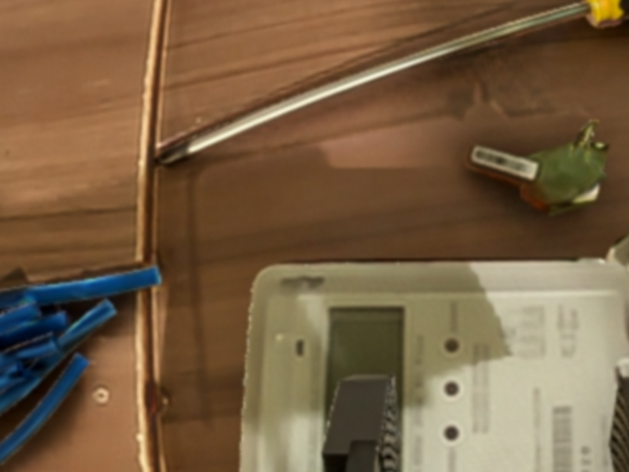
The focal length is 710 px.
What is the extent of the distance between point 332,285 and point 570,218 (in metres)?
0.088

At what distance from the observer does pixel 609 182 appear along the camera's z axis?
0.688 ft

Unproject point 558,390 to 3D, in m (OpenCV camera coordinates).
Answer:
(0.052, 0.033, 0.143)

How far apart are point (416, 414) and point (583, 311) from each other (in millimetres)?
43

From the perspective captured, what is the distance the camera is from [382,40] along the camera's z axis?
0.814ft

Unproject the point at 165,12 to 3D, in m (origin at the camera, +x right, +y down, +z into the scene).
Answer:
(-0.063, -0.090, 0.277)

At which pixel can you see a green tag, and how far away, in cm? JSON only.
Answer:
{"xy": [560, 165], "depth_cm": 18.8}

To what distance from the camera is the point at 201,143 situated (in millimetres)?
242

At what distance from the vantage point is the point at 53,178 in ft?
0.761

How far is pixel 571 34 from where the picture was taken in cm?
23.3

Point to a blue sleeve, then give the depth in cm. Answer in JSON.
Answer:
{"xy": [152, 276], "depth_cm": 21.3}

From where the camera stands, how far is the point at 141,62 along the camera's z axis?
0.250 meters

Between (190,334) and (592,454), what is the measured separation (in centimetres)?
13.1

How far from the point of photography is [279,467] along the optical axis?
15.1 centimetres

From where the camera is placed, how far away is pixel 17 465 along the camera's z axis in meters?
0.196
